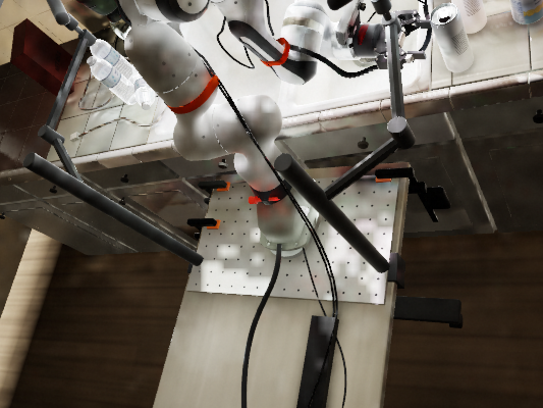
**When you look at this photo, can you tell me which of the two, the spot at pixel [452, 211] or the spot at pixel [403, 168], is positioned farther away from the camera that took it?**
spot at pixel [452, 211]

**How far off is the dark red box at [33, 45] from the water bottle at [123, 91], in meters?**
0.44

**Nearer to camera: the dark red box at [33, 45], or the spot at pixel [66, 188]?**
spot at pixel [66, 188]

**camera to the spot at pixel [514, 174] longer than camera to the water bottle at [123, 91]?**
No.

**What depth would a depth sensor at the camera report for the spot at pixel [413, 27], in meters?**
1.19

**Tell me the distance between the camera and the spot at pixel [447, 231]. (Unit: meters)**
1.84

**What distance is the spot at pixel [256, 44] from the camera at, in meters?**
1.12

